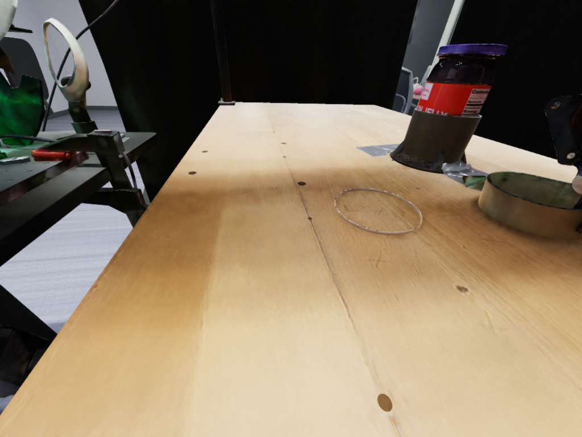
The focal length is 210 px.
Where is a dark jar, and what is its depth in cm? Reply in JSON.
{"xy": [468, 78], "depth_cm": 24.0}
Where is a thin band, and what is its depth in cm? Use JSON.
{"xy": [366, 189], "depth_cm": 23.5}
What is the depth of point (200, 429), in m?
0.08
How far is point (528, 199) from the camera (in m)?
0.23
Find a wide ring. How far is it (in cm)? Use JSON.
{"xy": [557, 200], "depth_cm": 21.0}
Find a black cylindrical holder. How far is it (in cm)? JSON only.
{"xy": [447, 148], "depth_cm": 27.9}
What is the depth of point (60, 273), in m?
1.17
